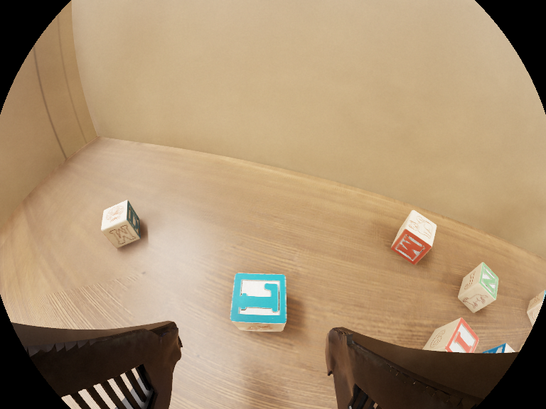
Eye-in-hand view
How much deeper does the surface at column 348, row 155 sit in the image than the white block at column 124, row 232 in metres? Round it. -> Around 0.05 meters.
What is the depth value of the surface at column 471, row 106 in metres? Round it. -> Around 0.10 meters.
The surface at column 92, row 199 — depth in metres? Round it. -> Around 0.20 meters.
From this vantage point, how far off is the surface at column 476, row 126 in metres? Round it. -> Around 0.11 meters.
camera to the surface at column 436, row 74 distance pls
I need it in metres. Round it. -> Around 0.10 meters.
What's the camera depth reading for the surface at column 456, row 314 in metres? Round it. -> Around 0.10 meters.
What's the camera depth reading for the surface at column 394, row 285 in metres? Round it. -> Around 0.13 meters.
what is distance between the white block at column 124, row 232 and the surface at column 436, row 74
I need it in metres. Round it. -> Around 0.31 meters.
